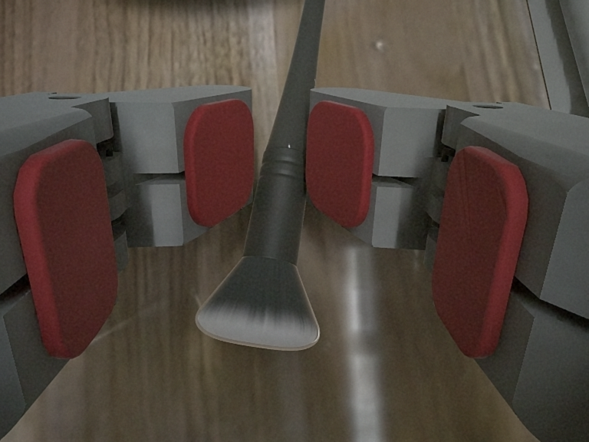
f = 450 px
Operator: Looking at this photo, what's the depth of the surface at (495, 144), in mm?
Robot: 64 mm
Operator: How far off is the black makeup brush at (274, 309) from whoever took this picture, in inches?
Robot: 4.7 in
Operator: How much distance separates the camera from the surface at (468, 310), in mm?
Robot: 68 mm
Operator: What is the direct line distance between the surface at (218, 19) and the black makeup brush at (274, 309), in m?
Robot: 0.140 m
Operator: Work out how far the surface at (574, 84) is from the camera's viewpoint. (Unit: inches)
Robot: 18.1 in
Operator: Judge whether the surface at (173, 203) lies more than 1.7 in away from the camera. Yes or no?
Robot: yes
